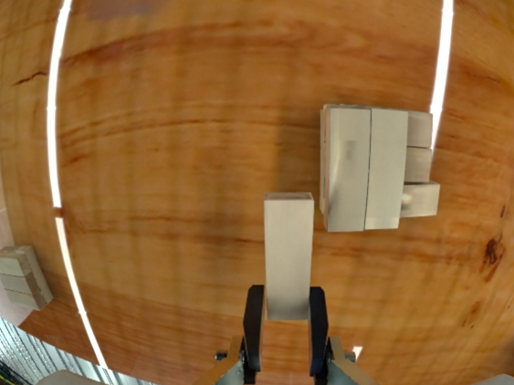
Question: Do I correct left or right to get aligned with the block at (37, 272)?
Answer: left

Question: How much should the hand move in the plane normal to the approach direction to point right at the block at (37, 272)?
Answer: left: 295 mm, then down: 40 mm

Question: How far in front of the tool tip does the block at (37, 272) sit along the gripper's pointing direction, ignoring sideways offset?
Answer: roughly 58 mm

